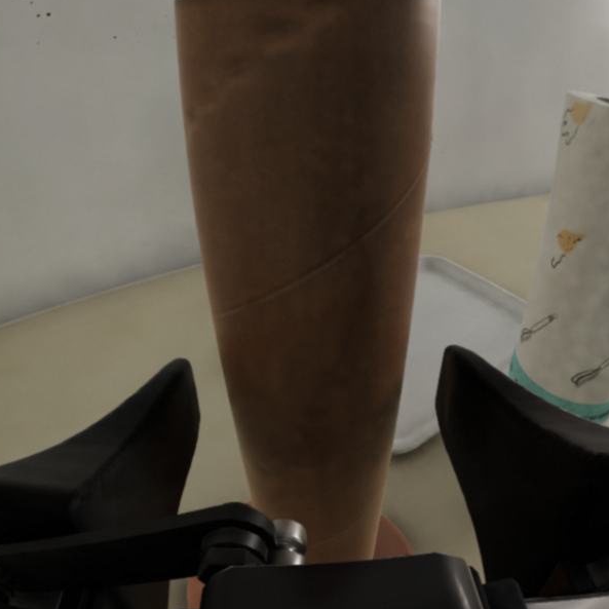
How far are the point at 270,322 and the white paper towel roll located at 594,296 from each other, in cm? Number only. 18.6
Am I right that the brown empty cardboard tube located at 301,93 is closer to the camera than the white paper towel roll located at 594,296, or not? Yes.
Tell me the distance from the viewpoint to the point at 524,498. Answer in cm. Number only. 7.1
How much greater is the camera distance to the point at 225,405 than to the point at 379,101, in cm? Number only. 28.5
